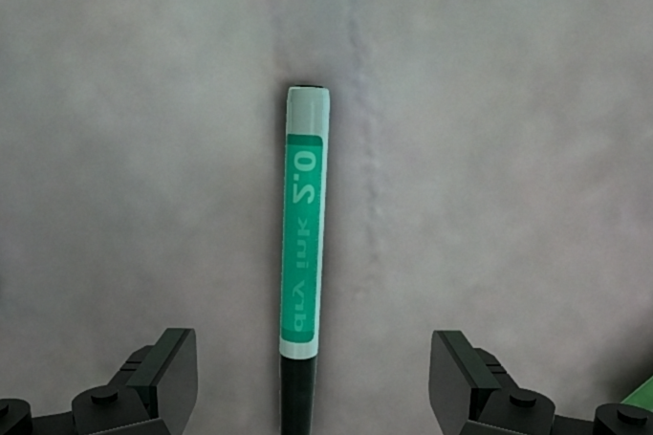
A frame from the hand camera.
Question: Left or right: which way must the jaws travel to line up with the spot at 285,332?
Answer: left

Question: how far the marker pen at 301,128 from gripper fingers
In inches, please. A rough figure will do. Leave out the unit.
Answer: 4

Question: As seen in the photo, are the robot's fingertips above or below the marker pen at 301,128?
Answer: below

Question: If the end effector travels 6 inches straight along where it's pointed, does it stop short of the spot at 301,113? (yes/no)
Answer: no

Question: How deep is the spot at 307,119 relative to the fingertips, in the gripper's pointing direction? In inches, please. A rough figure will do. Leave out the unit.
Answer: 3

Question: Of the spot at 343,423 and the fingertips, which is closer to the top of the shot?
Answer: the fingertips

